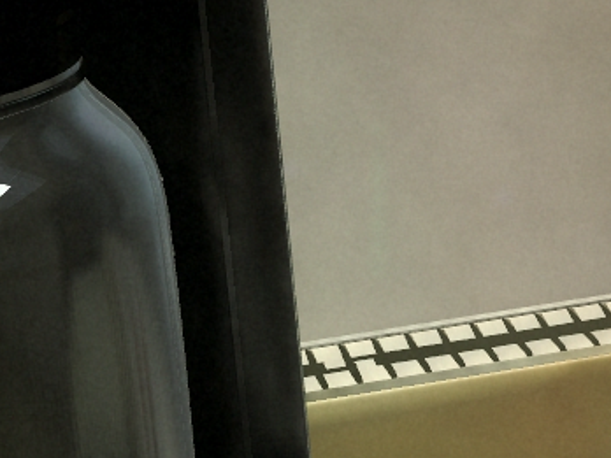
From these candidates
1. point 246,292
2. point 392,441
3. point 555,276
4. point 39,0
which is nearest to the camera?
point 39,0

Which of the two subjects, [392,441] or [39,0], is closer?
[39,0]

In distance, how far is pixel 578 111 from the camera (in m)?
0.960

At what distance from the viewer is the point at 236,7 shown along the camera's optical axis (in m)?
0.595

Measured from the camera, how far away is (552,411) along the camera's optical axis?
0.914 metres

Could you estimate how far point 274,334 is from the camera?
0.615 meters

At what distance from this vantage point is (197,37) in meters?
0.597

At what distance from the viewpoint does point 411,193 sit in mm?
955

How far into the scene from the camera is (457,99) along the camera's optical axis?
0.950m

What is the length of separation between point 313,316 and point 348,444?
72 millimetres

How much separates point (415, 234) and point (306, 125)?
0.199 feet

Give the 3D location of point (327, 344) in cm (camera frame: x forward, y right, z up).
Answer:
(94.8, 0.8, -4.4)

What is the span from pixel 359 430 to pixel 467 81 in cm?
14.2

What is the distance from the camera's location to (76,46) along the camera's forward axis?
569mm

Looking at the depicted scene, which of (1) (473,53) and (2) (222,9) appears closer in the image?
(2) (222,9)

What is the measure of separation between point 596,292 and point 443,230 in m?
0.067

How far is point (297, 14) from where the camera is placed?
3.054 feet

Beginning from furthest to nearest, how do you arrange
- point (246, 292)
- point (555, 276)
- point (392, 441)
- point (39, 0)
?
point (555, 276)
point (392, 441)
point (246, 292)
point (39, 0)

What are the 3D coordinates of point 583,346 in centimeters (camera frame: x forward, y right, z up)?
(92.3, 10.2, -4.3)

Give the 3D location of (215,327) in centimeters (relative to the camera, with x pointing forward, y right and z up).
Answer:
(62.7, -2.2, -2.4)

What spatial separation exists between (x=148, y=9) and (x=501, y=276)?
1.217 ft

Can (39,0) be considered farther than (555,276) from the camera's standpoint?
No

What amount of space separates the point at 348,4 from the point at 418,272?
10.8cm
